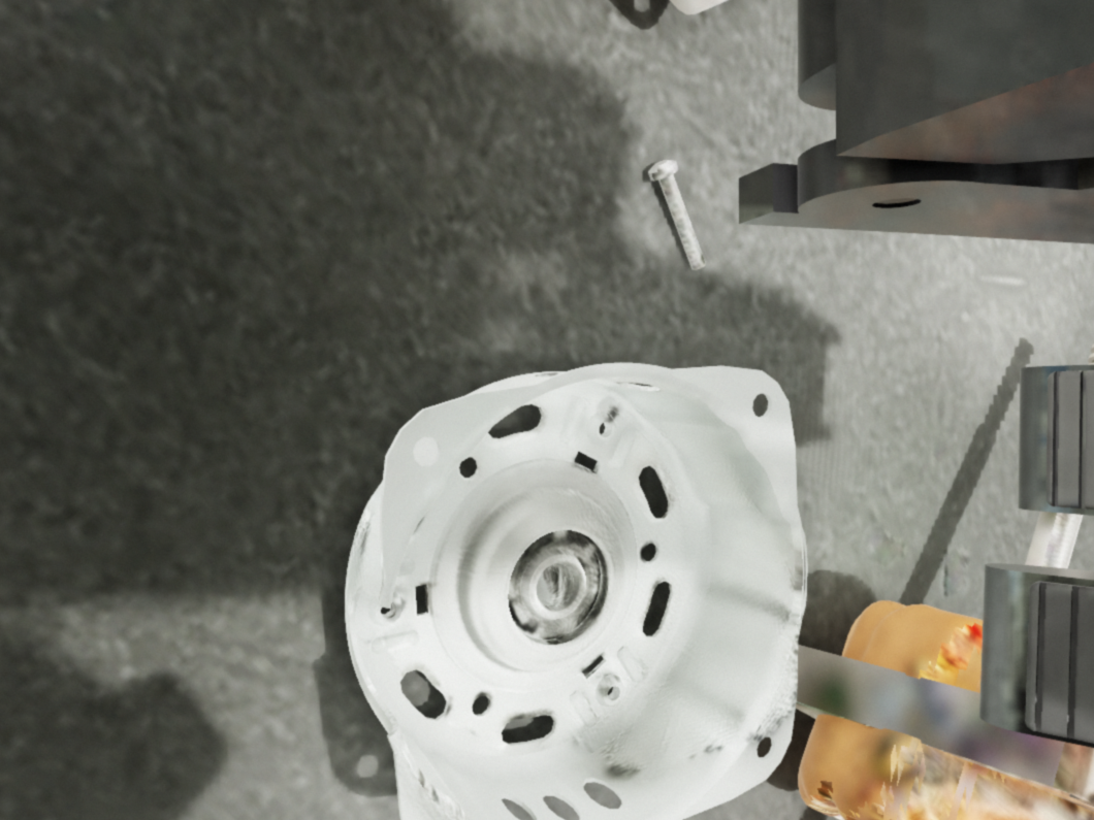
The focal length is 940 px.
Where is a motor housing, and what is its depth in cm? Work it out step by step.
Position in the image: (531, 623)
Edges: (349, 652), (806, 587)
Size in the image = √((806 - 349)² + (652 - 587)²) = 462 px
Real size ≈ 8.4 cm
Distance from the camera = focal length · real size / size in the image = 940 · 8.4 / 462 = 17.1 cm
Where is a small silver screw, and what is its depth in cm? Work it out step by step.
Position in the image: (689, 240)
Edges: (660, 162), (696, 270)
Size in the image = √((696 - 660)² + (270 - 162)²) = 114 px
Real size ≈ 2.3 cm
Distance from the camera = focal length · real size / size in the image = 940 · 2.3 / 114 = 19.0 cm
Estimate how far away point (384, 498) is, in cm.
13.4
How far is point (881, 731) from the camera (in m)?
0.184
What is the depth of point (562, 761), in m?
0.181
